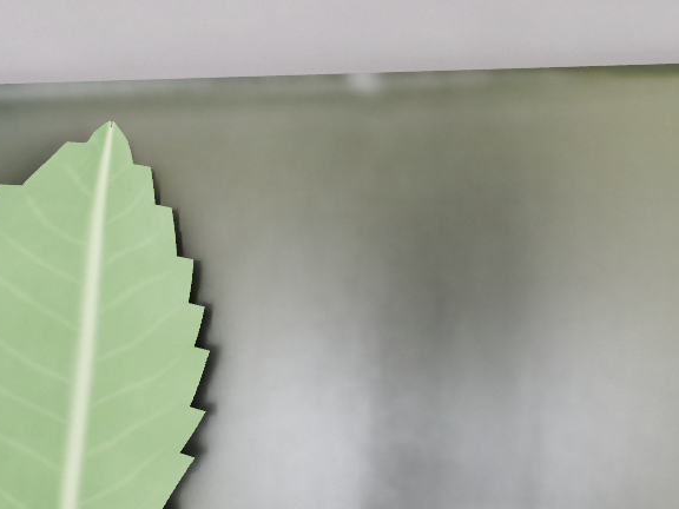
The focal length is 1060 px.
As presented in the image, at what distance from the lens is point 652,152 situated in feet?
0.498

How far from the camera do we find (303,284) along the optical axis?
154 millimetres

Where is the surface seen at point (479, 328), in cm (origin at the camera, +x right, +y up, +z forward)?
(2.0, -1.0, 15.0)

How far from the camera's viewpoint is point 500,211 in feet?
0.500

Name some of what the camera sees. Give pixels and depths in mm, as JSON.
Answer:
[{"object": "green leaf", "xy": [106, 335], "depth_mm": 153}]

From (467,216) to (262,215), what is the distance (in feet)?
0.098

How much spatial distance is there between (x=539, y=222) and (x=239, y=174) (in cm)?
4.4

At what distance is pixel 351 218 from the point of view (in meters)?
0.154

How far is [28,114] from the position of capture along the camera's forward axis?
0.528 ft

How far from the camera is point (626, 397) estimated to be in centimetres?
14.7

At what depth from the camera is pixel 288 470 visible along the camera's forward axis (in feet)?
0.492

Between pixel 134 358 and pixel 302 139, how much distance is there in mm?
40

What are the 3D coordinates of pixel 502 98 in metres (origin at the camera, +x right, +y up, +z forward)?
(0.024, 0.023, 0.155)

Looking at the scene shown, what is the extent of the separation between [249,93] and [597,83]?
0.168 ft

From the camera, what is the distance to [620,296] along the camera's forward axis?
149 millimetres
